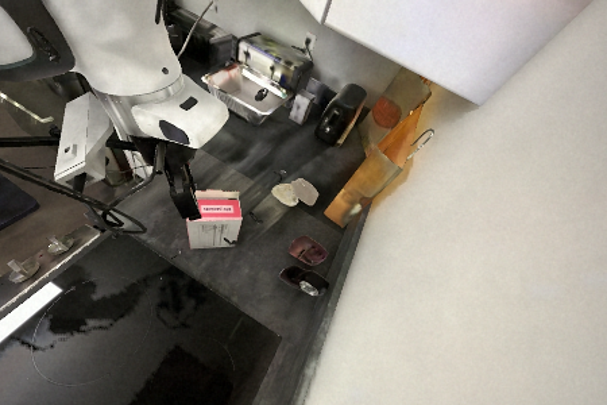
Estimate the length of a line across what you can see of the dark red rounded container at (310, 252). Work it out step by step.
True size: about 10.1 cm
Opposite edges: (292, 240), (322, 260)
Size in pixels = sqrt((322 - 292)^2 + (260 - 240)^2) = 36 px
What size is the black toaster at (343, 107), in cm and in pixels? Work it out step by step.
True size: about 31.0 cm
Opposite edges: (324, 142), (357, 85)
Size in pixels = sqrt((357 - 324)^2 + (142 - 85)^2) = 66 px
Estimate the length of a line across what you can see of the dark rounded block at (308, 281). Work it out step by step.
True size: about 12.7 cm
Opposite edges: (282, 270), (327, 289)
Size in pixels = sqrt((327 - 282)^2 + (289 - 270)^2) = 49 px
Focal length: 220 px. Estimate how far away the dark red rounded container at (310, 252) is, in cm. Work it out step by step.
Distance from the camera = focal length * true size / size in pixels = 220 * 10.1 / 36 = 61.7 cm
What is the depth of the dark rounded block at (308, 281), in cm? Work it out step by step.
Distance from the camera = focal length * true size / size in pixels = 220 * 12.7 / 49 = 57.0 cm
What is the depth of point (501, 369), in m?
0.164
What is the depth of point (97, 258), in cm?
52.9
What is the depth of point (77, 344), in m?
0.437
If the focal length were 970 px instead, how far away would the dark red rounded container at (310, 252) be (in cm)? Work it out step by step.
Distance from the camera = focal length * true size / size in pixels = 970 * 10.1 / 36 = 272.1 cm
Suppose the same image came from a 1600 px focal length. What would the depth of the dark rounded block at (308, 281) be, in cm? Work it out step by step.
Distance from the camera = focal length * true size / size in pixels = 1600 * 12.7 / 49 = 414.7 cm
